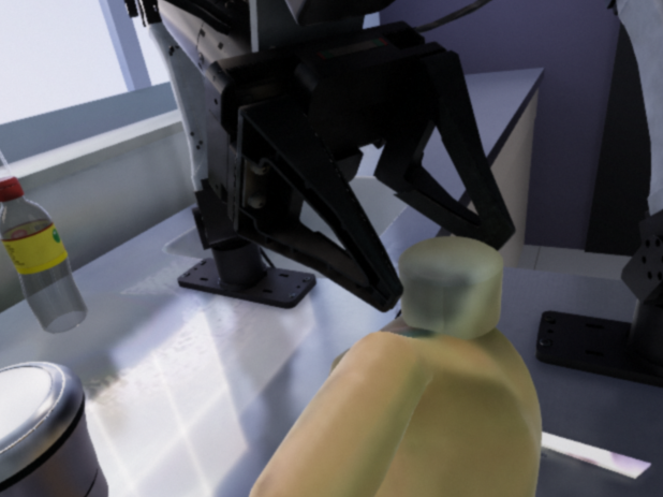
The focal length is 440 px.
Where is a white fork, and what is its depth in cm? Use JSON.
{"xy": [623, 463], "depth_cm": 30.3}
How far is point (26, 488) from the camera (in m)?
0.154
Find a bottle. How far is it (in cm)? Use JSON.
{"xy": [26, 222], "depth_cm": 52.2}
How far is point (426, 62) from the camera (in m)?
0.179
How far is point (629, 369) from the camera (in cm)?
36.3
